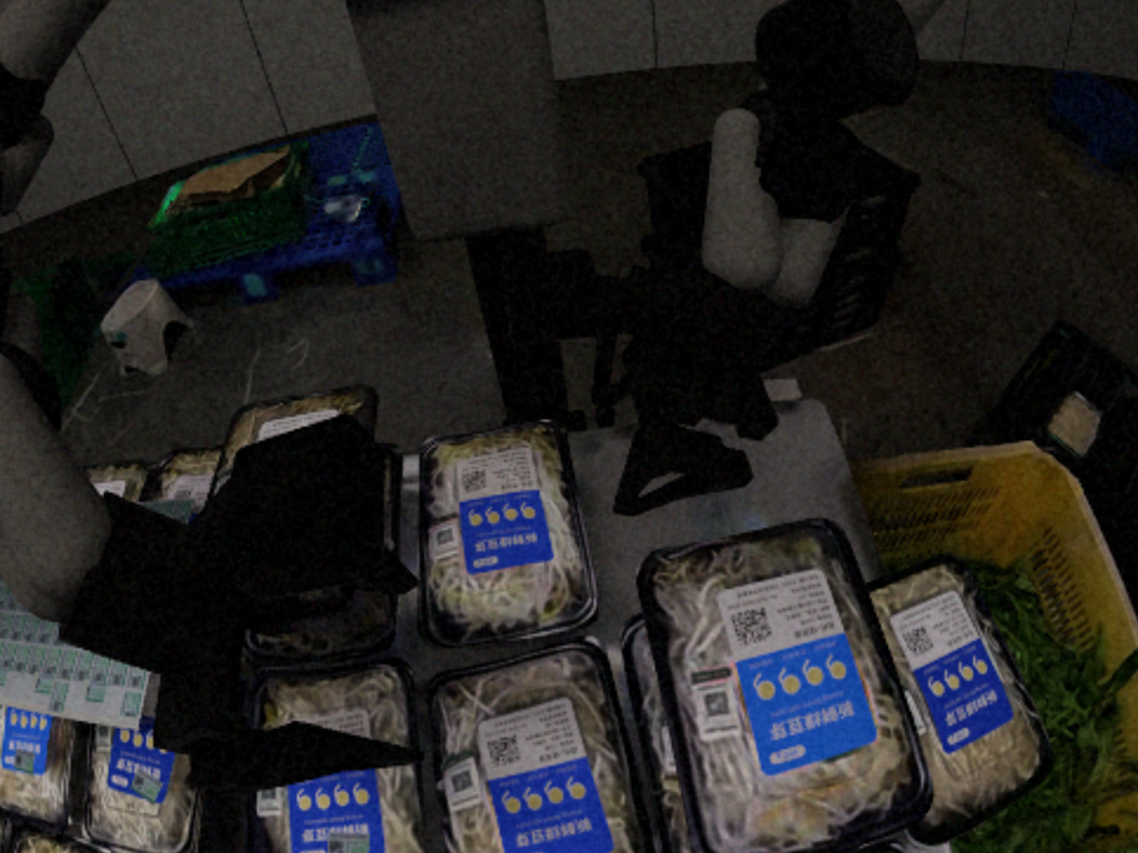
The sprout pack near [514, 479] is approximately 12.4 centimetres in width.
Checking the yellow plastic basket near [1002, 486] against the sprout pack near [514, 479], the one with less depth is the sprout pack.
